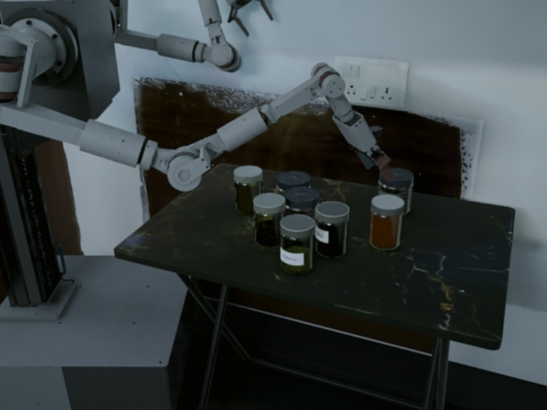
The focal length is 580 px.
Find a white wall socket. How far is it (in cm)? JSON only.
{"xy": [388, 80], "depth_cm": 172.9}
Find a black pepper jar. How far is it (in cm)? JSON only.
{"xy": [327, 245], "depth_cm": 136.0}
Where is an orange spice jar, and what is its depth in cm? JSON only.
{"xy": [382, 239], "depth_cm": 139.2}
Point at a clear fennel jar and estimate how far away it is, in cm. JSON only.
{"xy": [301, 251], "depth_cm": 129.0}
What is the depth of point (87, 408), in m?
1.61
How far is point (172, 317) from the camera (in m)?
1.72
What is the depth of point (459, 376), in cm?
200.9
